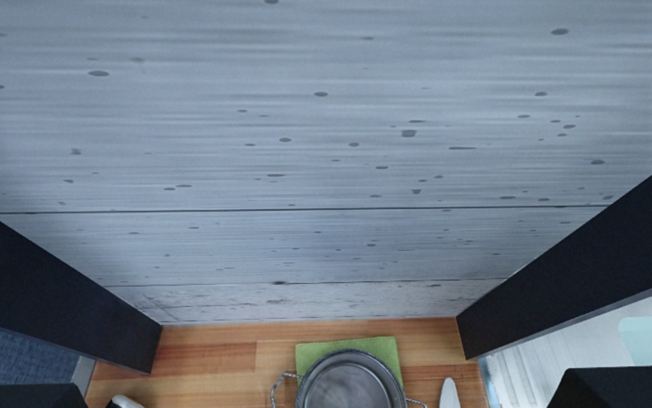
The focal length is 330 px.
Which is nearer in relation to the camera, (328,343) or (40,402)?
(40,402)

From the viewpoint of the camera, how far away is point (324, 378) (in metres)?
0.329

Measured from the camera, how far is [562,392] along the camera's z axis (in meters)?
0.048

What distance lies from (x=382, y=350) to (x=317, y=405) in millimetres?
83

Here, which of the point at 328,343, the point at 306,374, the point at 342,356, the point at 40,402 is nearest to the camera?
the point at 40,402

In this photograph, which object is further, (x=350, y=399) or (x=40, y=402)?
(x=350, y=399)

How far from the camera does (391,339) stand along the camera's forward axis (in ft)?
1.155

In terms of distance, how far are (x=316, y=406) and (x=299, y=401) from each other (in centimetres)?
3.1

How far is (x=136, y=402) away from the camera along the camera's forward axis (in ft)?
1.015

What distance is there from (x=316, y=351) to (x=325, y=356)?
3.4 centimetres

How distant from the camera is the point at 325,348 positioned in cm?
34.5

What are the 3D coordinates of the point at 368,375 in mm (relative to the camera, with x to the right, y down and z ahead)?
(43, 170, 332)

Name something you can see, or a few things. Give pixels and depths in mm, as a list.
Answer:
- toy knife (449, 387): 331 mm

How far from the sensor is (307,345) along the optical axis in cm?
34.6

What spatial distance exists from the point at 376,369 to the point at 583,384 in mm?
314

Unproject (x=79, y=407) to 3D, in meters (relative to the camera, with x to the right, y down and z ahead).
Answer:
(-0.034, 0.028, 0.046)

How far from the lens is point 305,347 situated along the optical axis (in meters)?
0.345

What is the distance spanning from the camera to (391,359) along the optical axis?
0.341m
